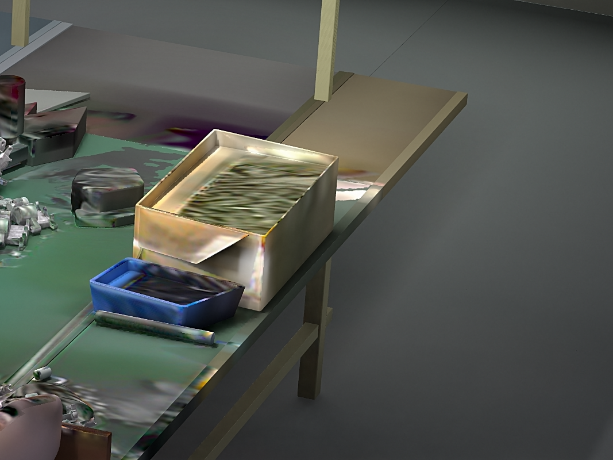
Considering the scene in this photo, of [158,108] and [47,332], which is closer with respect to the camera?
[47,332]

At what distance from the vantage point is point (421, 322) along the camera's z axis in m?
6.189

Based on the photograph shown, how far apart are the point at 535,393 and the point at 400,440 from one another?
0.410m

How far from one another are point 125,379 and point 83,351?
115 millimetres

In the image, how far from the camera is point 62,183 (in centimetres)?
489.9

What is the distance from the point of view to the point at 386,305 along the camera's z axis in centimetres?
626.9

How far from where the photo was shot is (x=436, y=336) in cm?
612.3

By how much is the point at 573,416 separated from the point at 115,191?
146.8 centimetres

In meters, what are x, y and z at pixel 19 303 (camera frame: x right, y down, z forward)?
(-0.465, 0.120, 4.389)

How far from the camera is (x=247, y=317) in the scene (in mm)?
4400

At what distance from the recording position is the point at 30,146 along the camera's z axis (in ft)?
16.245

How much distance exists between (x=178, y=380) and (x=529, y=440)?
1.659 m

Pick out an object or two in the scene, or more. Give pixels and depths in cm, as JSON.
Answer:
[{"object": "grey rod", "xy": [126, 322], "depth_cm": 430.8}]

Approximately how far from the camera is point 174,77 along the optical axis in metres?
5.495

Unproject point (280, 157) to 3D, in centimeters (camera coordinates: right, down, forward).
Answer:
(-4.6, -12.7, 475.3)

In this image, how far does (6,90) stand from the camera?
4.918 metres

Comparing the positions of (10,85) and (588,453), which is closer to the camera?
(10,85)

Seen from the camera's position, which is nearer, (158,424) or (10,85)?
(158,424)
